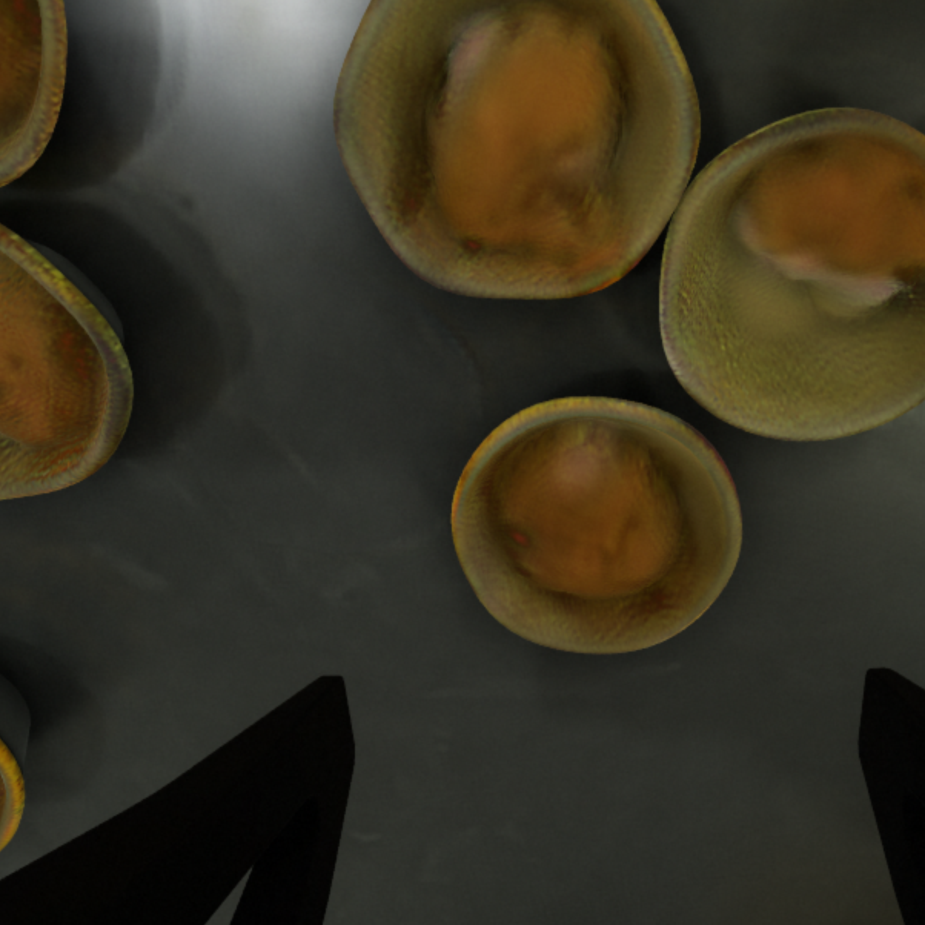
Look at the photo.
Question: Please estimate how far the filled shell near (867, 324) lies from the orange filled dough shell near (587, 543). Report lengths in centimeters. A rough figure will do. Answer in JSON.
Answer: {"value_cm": 6}

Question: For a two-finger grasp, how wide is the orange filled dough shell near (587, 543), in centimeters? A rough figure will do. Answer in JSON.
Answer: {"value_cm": 5}

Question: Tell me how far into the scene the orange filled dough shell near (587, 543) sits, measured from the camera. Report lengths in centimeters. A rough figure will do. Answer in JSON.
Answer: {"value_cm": 15}

